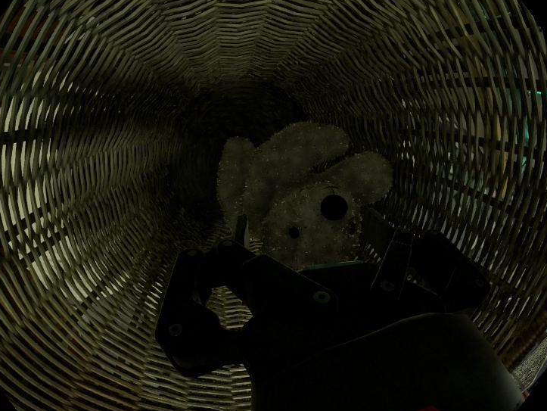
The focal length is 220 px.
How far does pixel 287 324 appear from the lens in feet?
0.224

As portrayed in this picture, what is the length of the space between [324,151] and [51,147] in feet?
0.518

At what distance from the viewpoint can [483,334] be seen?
0.080m

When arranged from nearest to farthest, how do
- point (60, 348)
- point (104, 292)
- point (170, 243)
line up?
1. point (60, 348)
2. point (104, 292)
3. point (170, 243)

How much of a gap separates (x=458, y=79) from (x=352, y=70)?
0.076m

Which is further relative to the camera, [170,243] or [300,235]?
[170,243]

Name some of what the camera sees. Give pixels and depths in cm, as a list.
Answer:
- woven basket [247, 65]: 18.0 cm

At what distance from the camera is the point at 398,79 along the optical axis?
0.109 metres

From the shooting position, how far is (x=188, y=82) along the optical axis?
0.535ft

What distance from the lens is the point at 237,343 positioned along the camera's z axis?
67 mm

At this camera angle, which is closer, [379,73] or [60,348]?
[60,348]

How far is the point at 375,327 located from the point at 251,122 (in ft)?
0.741

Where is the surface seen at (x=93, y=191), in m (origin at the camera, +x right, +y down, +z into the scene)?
(-0.116, -0.009, 0.112)

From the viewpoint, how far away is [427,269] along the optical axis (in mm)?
112

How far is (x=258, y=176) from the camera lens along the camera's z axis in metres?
0.157

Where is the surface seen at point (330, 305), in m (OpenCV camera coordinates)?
(0.019, 0.033, 0.067)

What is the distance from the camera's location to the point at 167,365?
11.5 cm

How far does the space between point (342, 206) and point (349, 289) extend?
46 mm
